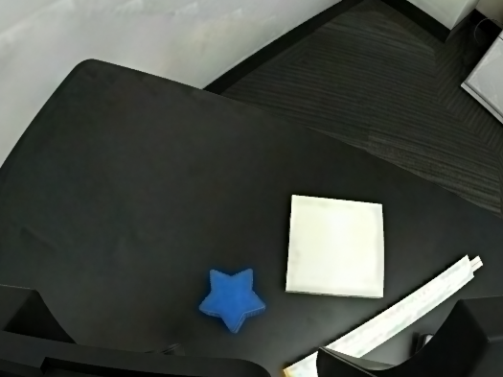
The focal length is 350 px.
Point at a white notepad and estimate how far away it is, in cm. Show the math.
Pixel: (322, 238)
Endpoints: (288, 243), (384, 250)
Span in pixels = sqrt((384 - 288)^2 + (250 - 243)^2) = 96 px
Physical span: about 7.8 cm
Depth = focal length * physical span / span in pixels = 350 * 7.8 / 96 = 28.4 cm
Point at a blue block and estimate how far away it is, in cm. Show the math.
Pixel: (225, 288)
Endpoints: (210, 290), (265, 308)
Span in pixels = sqrt((265 - 210)^2 + (308 - 290)^2) = 58 px
Physical span: about 3.8 cm
Depth = focal length * physical span / span in pixels = 350 * 3.8 / 58 = 22.9 cm
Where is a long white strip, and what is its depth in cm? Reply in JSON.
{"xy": [391, 317], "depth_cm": 25.3}
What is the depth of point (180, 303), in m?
0.261
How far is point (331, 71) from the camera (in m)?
1.386
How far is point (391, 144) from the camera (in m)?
1.275
